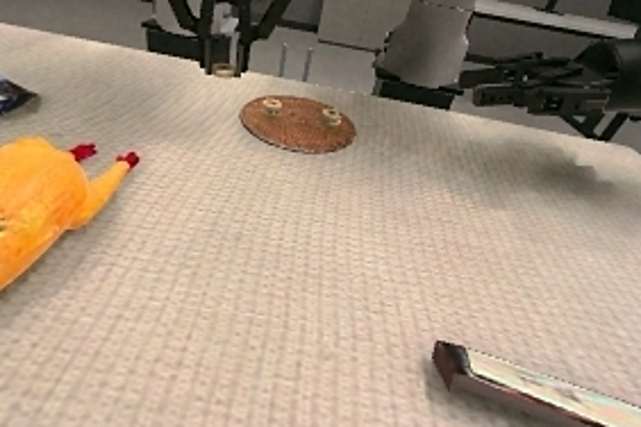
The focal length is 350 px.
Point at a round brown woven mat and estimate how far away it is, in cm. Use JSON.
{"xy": [298, 135], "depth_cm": 43.5}
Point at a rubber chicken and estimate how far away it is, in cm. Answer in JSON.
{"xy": [35, 201], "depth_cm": 21.6}
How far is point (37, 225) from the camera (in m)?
0.216
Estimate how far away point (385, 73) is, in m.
0.693
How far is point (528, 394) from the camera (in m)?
0.188
